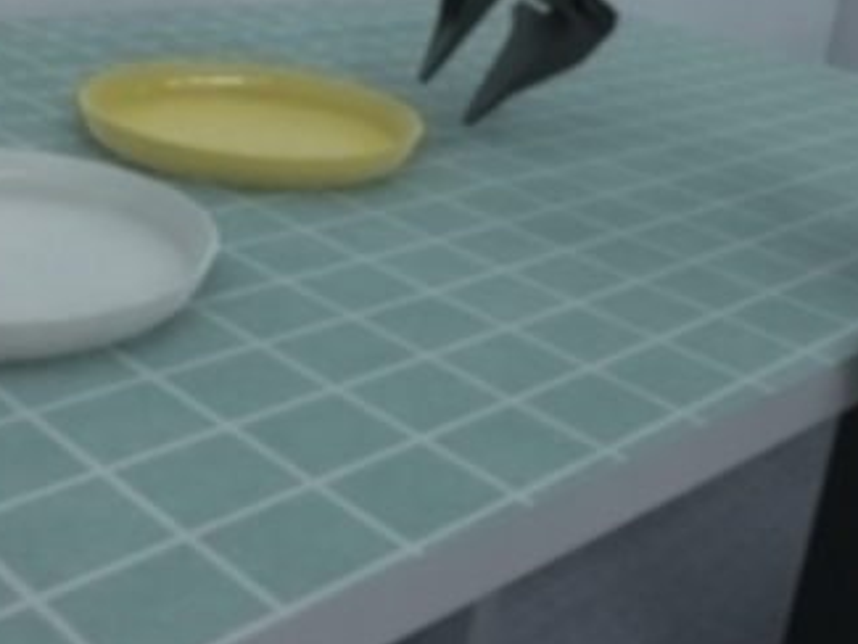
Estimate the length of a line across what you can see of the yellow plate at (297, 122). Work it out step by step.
Physical span: about 18.0 cm
Opposite edges: (81, 109), (417, 140)
Apparent span = sqrt((417 - 81)^2 + (140 - 109)^2) = 337 px
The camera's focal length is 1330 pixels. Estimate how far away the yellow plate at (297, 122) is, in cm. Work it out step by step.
Distance = focal length * physical span / apparent span = 1330 * 18.0 / 337 = 71.0 cm
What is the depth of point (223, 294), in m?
0.510
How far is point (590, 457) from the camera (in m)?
0.418
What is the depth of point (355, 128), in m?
0.747
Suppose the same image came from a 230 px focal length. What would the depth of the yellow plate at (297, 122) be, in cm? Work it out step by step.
Distance = focal length * physical span / apparent span = 230 * 18.0 / 337 = 12.3 cm
